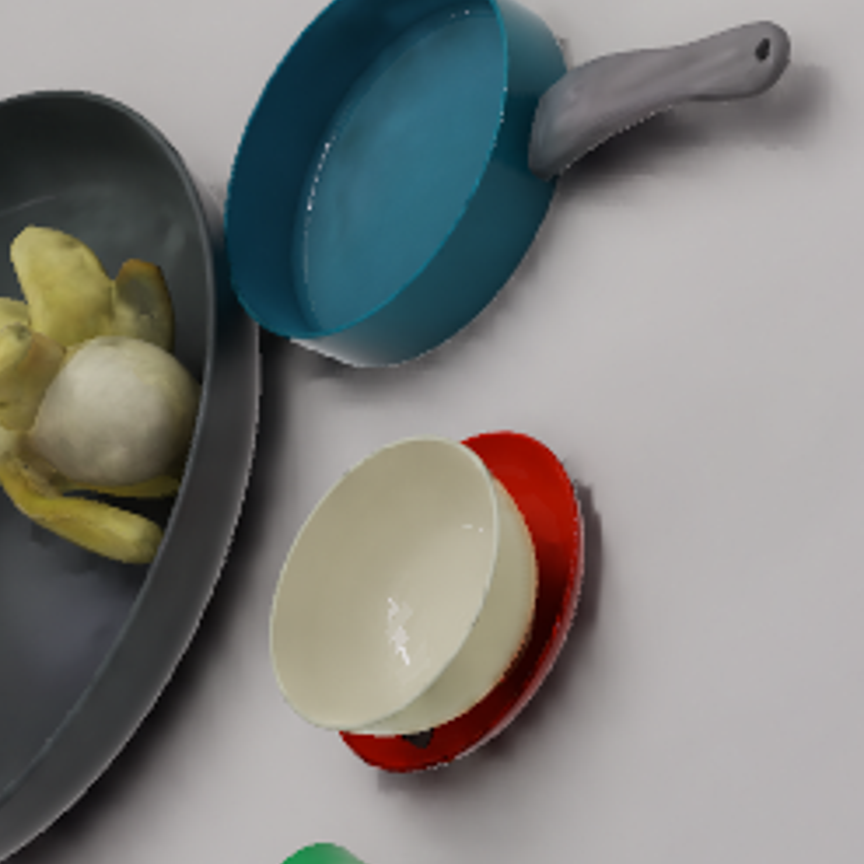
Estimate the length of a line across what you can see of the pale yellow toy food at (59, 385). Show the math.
Actual span: about 7.2 cm
Endpoints: (17, 507), (101, 266)
Span in pixels = sqrt((101 - 17)^2 + (507 - 266)^2) = 255 px
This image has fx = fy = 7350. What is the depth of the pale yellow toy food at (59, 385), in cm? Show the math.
Distance from the camera = focal length * actual span / span in pixels = 7350 * 7.2 / 255 = 207.5 cm
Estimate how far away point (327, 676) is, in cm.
191.2
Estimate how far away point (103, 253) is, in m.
2.12
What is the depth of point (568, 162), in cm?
194.5
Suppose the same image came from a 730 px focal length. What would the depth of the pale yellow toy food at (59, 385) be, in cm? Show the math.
Distance from the camera = focal length * actual span / span in pixels = 730 * 7.2 / 255 = 20.6 cm
